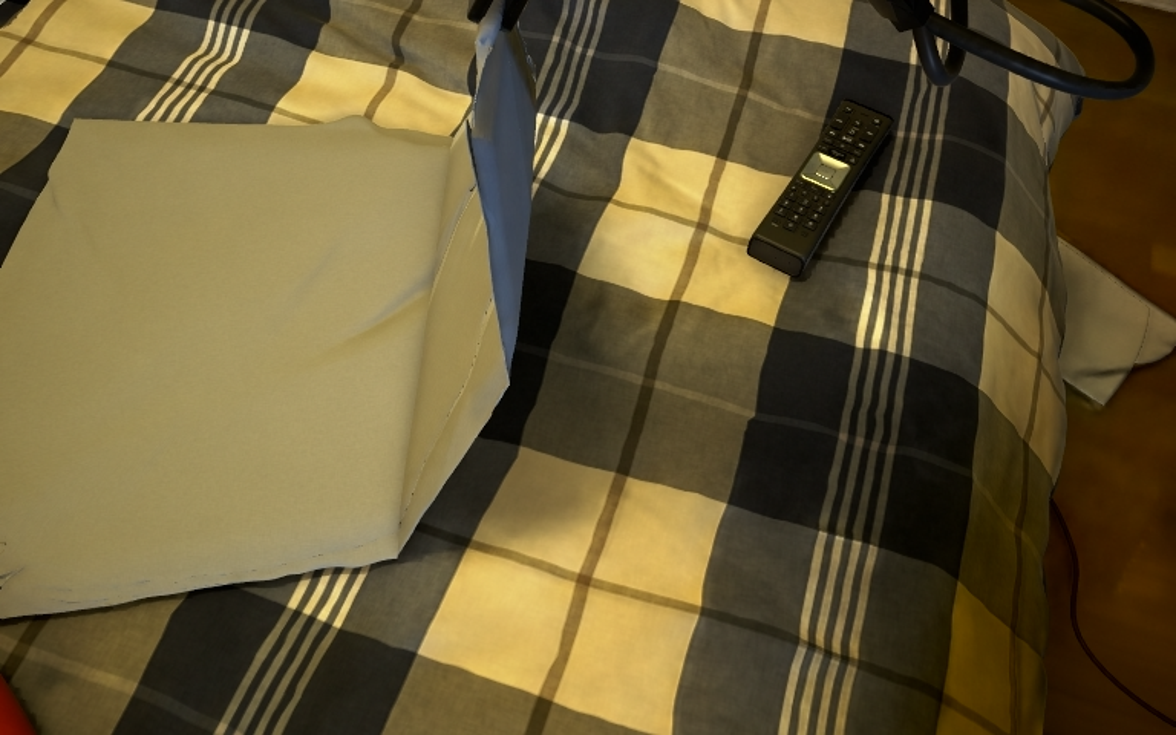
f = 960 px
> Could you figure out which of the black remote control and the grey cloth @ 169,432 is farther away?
black remote control
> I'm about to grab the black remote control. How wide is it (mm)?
45
